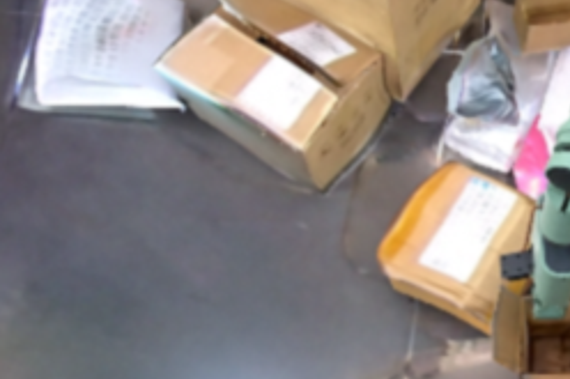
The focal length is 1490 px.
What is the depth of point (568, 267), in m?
1.522
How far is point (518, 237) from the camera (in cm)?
174.7
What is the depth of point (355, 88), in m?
1.862
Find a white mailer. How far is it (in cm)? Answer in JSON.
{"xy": [83, 67], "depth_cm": 205.0}
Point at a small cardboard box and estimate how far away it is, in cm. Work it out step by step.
Location: (329, 99)
Opposite edges: (198, 20), (376, 143)
Span in pixels = √((376 − 198)² + (143 − 20)²) = 216 px
Real span ≈ 28.2 cm
Distance from the camera = focal length × real span / span in pixels = 1490 × 28.2 / 216 = 194.5 cm
